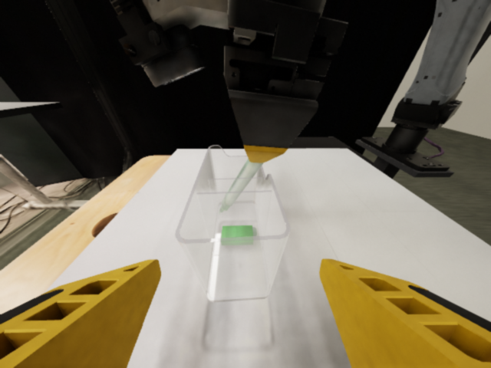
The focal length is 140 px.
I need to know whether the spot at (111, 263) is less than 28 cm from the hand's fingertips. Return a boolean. true
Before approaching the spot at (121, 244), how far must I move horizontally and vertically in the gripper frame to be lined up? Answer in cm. In the gripper's own frame, pointing the fingers straight at the spot at (121, 244) calls for a shift of 15 cm to the left and 5 cm down.
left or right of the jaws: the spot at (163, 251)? To bring the tool in line with the spot at (163, 251), nudge it left.
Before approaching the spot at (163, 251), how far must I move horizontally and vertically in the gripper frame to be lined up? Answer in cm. The alignment correction needed for the spot at (163, 251) in the gripper's own frame is 9 cm to the left and 5 cm down.
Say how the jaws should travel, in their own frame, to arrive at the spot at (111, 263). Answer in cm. The fingertips will meet the spot at (111, 263) after a gripper-frame move of 15 cm to the left, 6 cm down and 6 cm forward.
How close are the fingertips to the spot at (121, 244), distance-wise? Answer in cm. The spot at (121, 244) lies roughly 18 cm from the fingertips.
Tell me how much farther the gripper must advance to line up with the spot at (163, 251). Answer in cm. In the gripper's forward direction, the gap from the tips to the spot at (163, 251) measures 7 cm.
